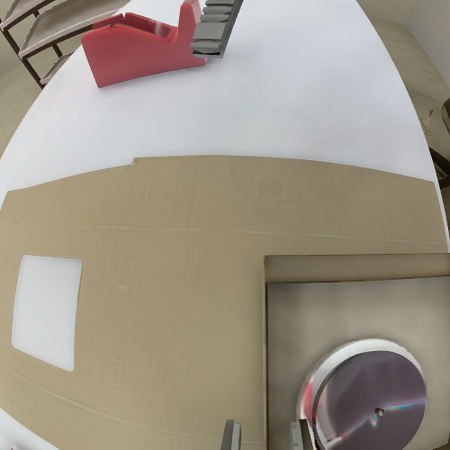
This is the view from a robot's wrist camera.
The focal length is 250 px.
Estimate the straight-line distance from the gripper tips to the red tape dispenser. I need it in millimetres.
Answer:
roughly 380 millimetres
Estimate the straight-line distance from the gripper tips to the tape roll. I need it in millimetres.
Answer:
roughly 50 millimetres
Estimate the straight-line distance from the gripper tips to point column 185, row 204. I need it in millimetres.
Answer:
roughly 165 millimetres
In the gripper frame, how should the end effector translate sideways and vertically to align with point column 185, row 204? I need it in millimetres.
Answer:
62 millimetres left, 89 millimetres up
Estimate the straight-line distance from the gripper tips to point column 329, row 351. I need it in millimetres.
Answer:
roughly 74 millimetres
